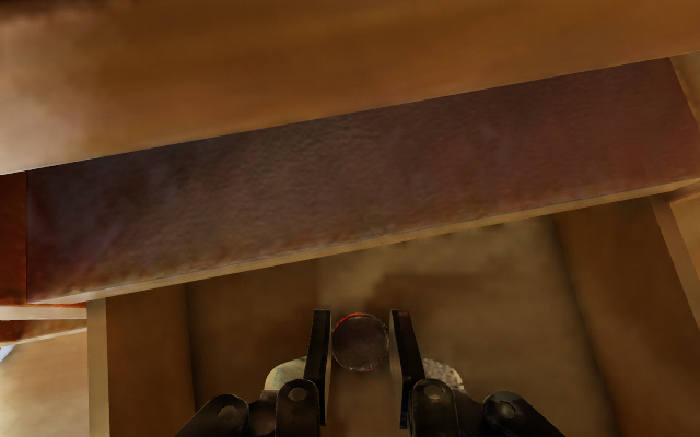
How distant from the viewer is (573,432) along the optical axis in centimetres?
16.9

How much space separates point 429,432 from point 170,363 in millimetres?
110

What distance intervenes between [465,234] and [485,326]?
0.043 meters

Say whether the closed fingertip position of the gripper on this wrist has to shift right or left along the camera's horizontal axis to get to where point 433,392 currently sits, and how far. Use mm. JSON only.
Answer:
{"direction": "right", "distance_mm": 19}

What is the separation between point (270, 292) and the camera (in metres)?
0.185

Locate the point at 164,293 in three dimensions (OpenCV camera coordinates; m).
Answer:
(-0.078, 0.031, 0.165)

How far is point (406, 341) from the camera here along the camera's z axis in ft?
0.443

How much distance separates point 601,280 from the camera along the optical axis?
6.39 inches

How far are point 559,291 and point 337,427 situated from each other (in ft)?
0.390

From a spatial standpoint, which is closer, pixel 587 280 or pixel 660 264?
pixel 660 264

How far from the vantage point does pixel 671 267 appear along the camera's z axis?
0.413ft

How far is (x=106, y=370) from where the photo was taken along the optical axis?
0.119m

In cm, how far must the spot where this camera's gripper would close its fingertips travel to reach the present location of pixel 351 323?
0.4

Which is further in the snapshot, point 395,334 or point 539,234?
point 539,234

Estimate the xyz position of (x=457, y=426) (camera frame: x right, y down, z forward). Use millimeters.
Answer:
(28, 54, 101)

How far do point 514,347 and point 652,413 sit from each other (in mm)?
51

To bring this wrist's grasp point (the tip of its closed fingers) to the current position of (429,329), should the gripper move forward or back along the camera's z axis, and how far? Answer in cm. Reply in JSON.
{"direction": "forward", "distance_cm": 2.2}

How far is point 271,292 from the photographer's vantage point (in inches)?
7.28

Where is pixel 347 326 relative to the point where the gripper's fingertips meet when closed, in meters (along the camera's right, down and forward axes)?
(-0.005, 0.000, 0.002)

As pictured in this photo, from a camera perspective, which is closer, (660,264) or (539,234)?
(660,264)

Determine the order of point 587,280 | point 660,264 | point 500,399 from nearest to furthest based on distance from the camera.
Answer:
point 500,399
point 660,264
point 587,280

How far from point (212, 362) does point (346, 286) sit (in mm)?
69

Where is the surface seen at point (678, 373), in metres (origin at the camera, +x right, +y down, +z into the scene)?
(0.110, 0.052, 0.131)

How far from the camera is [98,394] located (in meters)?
0.118

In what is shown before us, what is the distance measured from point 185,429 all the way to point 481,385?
126mm

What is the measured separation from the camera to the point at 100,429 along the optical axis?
11.5 centimetres

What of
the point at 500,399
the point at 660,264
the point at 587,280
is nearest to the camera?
the point at 500,399
